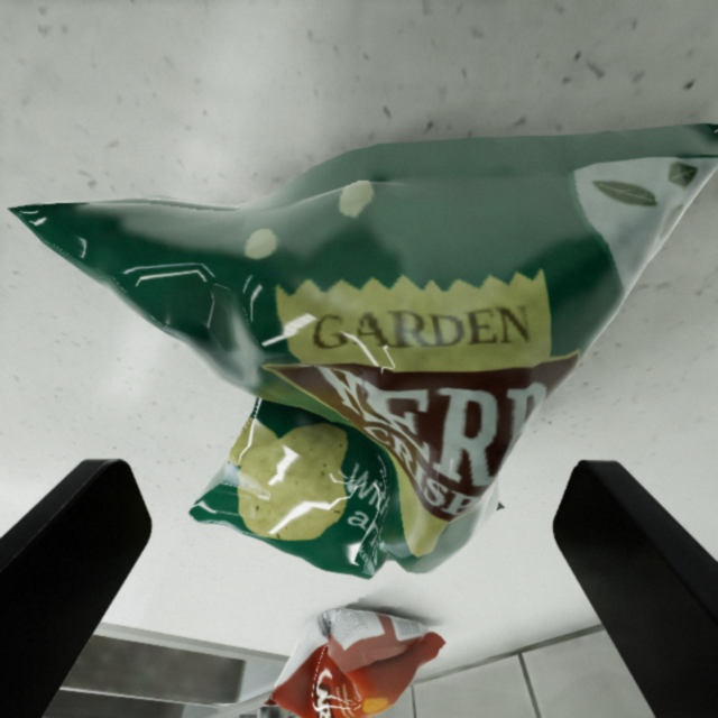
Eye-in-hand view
- Horizontal and vertical move so the jaws point at the red chip bag at (324, 666)?
Options: left: 3 cm, down: 34 cm | right: 3 cm, up: 34 cm | left: 3 cm, up: 34 cm | right: 3 cm, down: 34 cm
- left: 3 cm, down: 34 cm
- Horizontal and vertical move so the jaws point at the spot at pixel (36, 327)?
Options: right: 13 cm, up: 1 cm | left: 13 cm, up: 1 cm
- left: 13 cm, up: 1 cm
- Horizontal and vertical move so the jaws point at the spot at pixel (592, 100)?
Options: left: 7 cm, up: 8 cm | right: 7 cm, down: 8 cm | left: 7 cm, down: 8 cm | right: 7 cm, up: 8 cm
- right: 7 cm, up: 8 cm
- Horizontal and vertical move so the jaws point at the spot at pixel (256, 599)?
Options: left: 9 cm, up: 29 cm | right: 9 cm, up: 29 cm | left: 9 cm, down: 29 cm | right: 9 cm, down: 29 cm
- left: 9 cm, down: 29 cm
- how much further forward from the gripper tips to the spot at pixel (256, 599)
Options: 7 cm | 12 cm | 2 cm | 4 cm
- 12 cm
